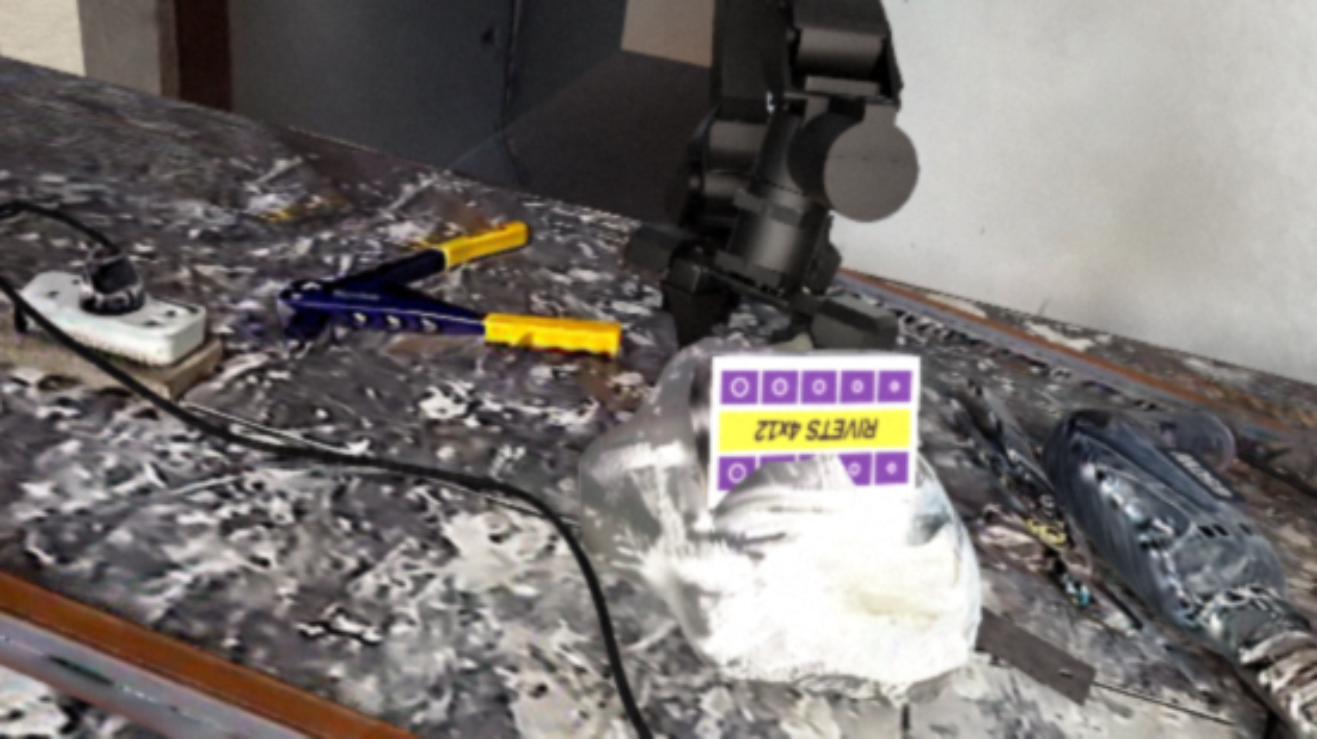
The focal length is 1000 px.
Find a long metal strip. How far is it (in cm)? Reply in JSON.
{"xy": [185, 685], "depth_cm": 42.3}
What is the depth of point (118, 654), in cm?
43.2
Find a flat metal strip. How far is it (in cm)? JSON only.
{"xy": [993, 627], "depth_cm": 54.7}
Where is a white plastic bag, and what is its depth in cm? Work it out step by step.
Location: (873, 599)
Endpoints: (647, 395), (951, 686)
Apparent span = √((951 − 647)² + (686 − 395)²) = 421 px
Actual span ≈ 20.1 cm
Depth = focal length × actual span / apparent span = 1000 × 20.1 / 421 = 47.7 cm
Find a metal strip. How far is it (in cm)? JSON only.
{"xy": [1311, 457], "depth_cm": 74.7}
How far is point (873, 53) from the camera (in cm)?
61.2
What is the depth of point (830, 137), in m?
0.556
